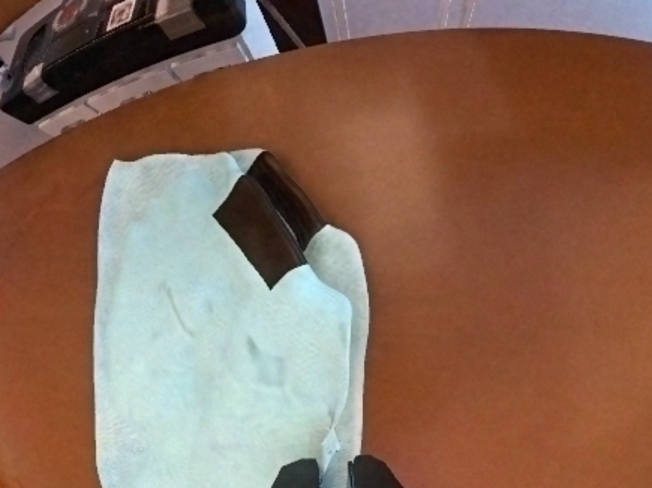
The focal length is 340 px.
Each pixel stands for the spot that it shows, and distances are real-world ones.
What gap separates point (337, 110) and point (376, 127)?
2.1 cm

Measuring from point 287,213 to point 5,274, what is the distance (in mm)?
233

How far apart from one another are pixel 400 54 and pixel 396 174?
0.220 ft

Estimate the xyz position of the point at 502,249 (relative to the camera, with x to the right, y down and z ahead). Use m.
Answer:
(0.076, 0.003, 0.132)

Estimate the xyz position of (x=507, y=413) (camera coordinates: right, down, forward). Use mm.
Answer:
(80, 74, 121)

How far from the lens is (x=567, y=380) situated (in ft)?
0.387

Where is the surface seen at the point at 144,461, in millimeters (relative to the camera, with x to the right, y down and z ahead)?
(-92, 115, 133)

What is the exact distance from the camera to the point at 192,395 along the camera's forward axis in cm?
13.2

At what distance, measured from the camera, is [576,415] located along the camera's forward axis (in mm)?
114

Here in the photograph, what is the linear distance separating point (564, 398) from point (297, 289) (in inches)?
5.18

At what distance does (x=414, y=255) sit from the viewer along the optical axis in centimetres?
13.7

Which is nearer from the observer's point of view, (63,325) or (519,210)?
(519,210)

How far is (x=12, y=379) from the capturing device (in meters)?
0.162

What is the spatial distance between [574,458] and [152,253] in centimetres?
23.1

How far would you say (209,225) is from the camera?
0.459 ft

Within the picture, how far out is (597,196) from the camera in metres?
0.127

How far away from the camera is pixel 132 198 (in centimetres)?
15.6

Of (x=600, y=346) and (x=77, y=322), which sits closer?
(x=600, y=346)

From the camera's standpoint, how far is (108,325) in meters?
0.148

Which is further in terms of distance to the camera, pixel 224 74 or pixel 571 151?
pixel 224 74

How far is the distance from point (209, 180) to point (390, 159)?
0.084 metres
